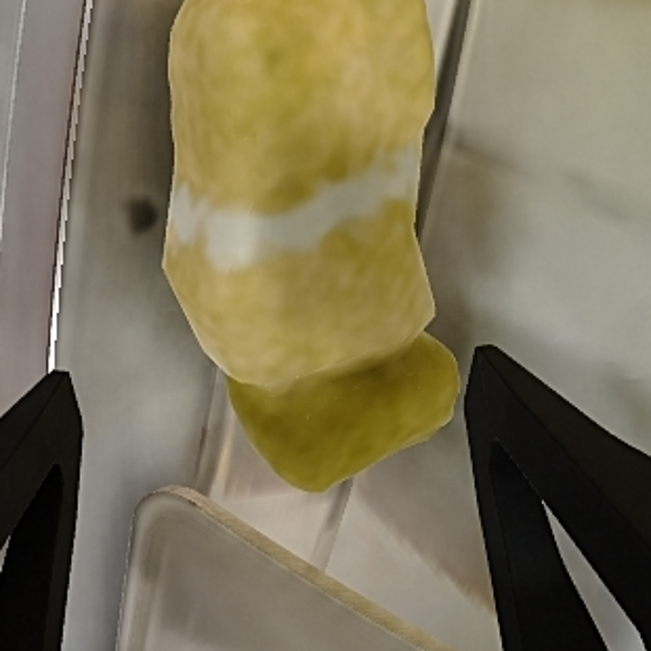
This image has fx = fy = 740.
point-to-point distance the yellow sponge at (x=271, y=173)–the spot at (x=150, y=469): 4 in
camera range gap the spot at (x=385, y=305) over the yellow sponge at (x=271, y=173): 1 in
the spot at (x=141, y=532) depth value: 7 in
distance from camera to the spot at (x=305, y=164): 5 in
